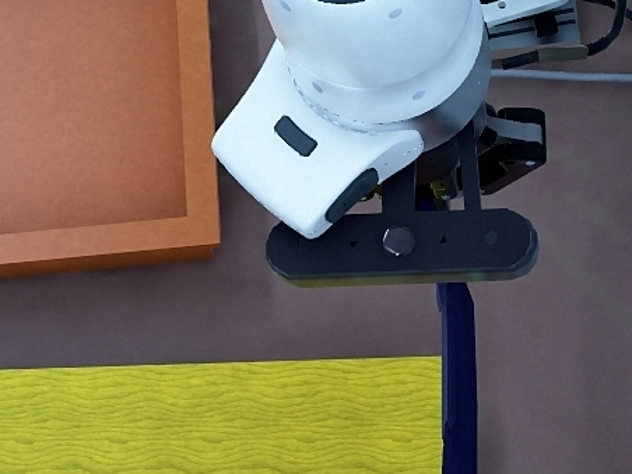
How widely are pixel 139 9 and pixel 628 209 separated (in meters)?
0.40

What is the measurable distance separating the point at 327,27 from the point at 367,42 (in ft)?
0.06

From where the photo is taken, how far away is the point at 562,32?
1.88m

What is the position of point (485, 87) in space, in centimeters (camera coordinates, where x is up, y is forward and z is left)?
(6.7, 115.2, -7.6)

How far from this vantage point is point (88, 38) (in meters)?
1.94

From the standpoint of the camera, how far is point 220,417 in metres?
1.76

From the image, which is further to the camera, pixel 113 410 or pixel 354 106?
pixel 113 410

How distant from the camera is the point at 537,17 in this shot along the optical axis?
6.167 ft

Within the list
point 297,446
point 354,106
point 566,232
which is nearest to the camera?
point 354,106

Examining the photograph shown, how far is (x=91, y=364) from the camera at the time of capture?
1.86 metres

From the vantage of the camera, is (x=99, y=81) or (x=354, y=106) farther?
(x=99, y=81)

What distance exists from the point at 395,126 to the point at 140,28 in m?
0.85

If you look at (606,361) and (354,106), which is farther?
(606,361)

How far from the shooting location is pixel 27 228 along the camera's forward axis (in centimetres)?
189.8

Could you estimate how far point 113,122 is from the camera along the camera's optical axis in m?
1.92

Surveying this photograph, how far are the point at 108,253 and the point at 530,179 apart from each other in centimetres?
31.1

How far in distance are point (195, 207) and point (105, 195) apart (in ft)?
0.36

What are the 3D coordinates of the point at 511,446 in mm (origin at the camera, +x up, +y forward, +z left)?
(-147, 1810, -137)

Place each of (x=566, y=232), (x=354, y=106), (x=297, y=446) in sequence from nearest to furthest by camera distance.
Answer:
(x=354, y=106)
(x=297, y=446)
(x=566, y=232)

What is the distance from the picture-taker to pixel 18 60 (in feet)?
6.37

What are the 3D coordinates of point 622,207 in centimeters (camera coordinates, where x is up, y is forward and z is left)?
(2.1, 185.8, -22.1)

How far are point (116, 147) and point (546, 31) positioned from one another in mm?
327

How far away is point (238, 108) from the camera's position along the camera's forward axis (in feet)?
3.76
